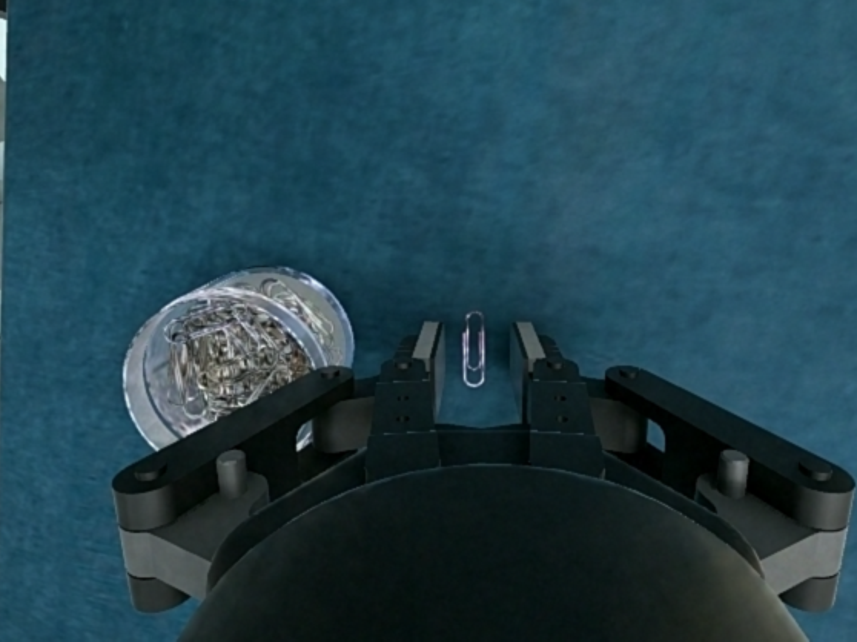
Prompt: what in-plane offset gets the end effector aligned with the spot at 54,171 in the wrist cam view
Response: Left 0.141 metres / up 0.062 metres

Prompt: Please state the horizontal and vertical adjustment that aligns the gripper's axis with the spot at 23,570.
Response: Left 0.180 metres / down 0.094 metres

Prompt: Please state the horizontal and vertical adjustment that aligns the gripper's axis with the spot at 512,260.
Response: Right 0.012 metres / up 0.032 metres

Prompt: How far forward must the end effector still travel before its fingertips draw level with the spot at 54,171?
Response: 0.008 metres

